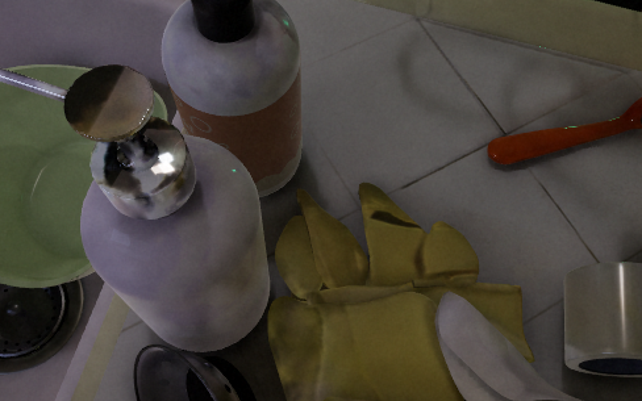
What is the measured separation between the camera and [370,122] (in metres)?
0.429

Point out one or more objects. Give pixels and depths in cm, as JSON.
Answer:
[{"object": "sink strainer", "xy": [194, 383], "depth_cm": 33.5}]

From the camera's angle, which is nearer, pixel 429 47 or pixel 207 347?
pixel 207 347

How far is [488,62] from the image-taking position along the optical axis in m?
0.452

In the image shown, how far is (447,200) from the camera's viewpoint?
40.7cm

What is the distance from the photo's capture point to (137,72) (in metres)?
0.199

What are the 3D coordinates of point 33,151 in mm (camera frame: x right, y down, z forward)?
(-261, -44, 601)

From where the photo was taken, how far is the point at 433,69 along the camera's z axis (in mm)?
448

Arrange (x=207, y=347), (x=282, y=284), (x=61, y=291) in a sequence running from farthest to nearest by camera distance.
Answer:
(x=61, y=291), (x=282, y=284), (x=207, y=347)

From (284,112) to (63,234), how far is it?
1.101 ft

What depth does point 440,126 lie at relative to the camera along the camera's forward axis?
0.429m

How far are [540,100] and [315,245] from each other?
20.2 centimetres

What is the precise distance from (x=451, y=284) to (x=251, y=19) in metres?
0.170

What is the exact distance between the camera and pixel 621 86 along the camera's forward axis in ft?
1.464

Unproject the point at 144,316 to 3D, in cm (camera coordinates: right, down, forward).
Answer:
(-8.0, 5.3, 29.6)

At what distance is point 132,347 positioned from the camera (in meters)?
0.364

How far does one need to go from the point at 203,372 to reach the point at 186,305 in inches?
1.82

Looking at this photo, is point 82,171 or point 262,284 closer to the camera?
point 262,284
